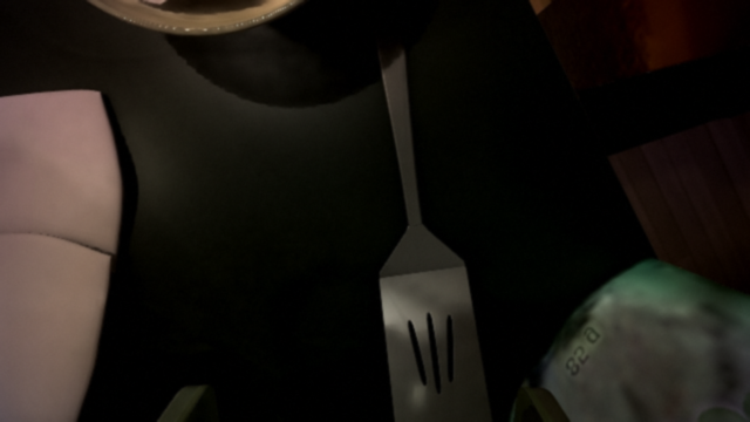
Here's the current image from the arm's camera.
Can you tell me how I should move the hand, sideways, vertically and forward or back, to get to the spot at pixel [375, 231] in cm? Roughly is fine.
0 centimetres right, 0 centimetres up and 13 centimetres forward
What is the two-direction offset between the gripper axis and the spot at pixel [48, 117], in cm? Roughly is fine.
19 centimetres left and 7 centimetres up
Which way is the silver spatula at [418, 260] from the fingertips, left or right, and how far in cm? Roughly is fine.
3 centimetres right
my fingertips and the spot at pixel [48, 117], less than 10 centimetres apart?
No
